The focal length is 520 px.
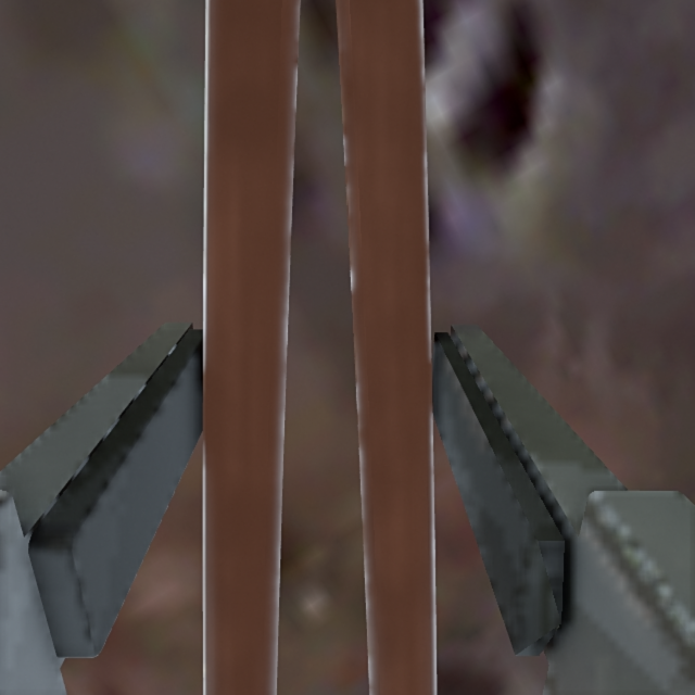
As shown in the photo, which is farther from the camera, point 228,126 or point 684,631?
point 228,126

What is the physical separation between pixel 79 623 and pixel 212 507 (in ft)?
0.104

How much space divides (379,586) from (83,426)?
5.2 centimetres

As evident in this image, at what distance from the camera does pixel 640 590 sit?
30mm

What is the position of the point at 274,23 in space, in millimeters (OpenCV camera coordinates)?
(-9, -38, 60)

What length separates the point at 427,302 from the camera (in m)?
0.075

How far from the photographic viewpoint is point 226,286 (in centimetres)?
6.5

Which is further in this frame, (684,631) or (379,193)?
(379,193)

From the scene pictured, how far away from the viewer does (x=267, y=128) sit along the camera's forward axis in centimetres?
6.2

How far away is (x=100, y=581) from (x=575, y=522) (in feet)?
0.124

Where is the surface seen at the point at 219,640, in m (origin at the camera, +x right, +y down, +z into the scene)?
(-0.018, 0.042, 0.075)

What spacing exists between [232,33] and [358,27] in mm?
16

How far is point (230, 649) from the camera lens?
0.074 metres

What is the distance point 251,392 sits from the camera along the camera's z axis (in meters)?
0.068

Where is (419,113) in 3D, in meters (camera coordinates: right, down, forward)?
(0.010, -0.031, 0.069)

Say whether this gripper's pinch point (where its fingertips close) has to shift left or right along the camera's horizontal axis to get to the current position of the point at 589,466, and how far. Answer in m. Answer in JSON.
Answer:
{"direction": "right", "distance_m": 0.025}

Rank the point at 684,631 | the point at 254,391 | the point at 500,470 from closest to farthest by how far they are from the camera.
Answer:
the point at 684,631, the point at 500,470, the point at 254,391

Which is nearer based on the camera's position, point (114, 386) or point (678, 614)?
point (678, 614)

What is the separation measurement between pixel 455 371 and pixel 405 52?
1.62 inches

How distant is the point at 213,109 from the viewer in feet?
0.204

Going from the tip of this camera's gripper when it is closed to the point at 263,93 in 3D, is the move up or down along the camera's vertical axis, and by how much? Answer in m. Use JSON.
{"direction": "up", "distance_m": 0.033}

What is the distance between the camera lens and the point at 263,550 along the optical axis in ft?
0.240

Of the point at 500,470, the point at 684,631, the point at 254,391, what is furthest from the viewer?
the point at 254,391

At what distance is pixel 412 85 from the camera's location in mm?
67

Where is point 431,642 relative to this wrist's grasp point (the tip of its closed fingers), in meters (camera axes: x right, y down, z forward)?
(0.018, 0.045, 0.003)

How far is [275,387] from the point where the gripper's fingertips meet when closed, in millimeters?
13

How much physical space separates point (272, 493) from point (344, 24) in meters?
0.064
